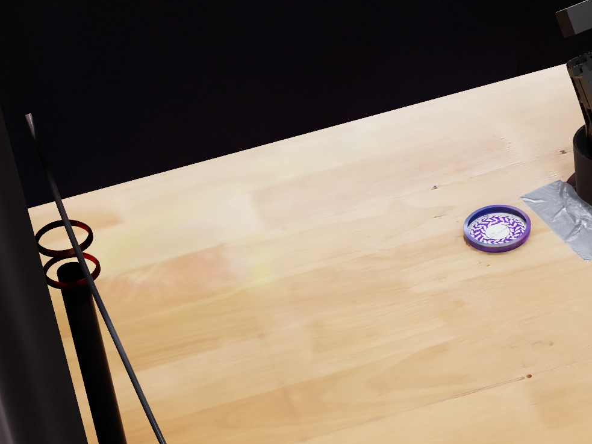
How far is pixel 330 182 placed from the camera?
222.6cm

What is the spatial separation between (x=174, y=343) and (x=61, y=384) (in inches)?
28.64

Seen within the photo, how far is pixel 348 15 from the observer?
98.97 inches

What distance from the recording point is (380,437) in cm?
192.2

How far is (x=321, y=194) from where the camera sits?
2.21 meters

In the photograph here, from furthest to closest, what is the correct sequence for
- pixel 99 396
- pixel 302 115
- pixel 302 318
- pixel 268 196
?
pixel 302 115 > pixel 268 196 > pixel 302 318 > pixel 99 396

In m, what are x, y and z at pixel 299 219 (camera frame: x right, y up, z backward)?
(0.003, 0.002, -2.184)

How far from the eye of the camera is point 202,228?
2.19 metres

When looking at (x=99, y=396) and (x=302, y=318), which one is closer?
(x=99, y=396)

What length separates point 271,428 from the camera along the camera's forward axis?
1.95 meters

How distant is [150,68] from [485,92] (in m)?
0.42

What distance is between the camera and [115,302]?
2.12 meters

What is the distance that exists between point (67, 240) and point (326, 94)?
493 mm

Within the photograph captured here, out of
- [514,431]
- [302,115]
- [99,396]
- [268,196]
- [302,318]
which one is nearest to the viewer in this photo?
[99,396]

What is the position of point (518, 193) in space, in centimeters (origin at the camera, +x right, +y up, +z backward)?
(22.4, 2.9, -217.3)

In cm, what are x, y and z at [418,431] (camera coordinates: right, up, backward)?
(10.9, -18.6, -192.2)

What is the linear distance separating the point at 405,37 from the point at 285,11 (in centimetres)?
14.7

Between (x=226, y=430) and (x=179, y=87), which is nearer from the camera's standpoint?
(x=226, y=430)

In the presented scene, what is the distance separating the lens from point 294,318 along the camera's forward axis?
6.772 feet

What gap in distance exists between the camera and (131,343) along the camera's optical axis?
206.6 cm

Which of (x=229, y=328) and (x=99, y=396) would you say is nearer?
(x=99, y=396)

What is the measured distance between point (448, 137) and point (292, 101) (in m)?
0.36

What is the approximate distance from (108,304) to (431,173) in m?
0.36
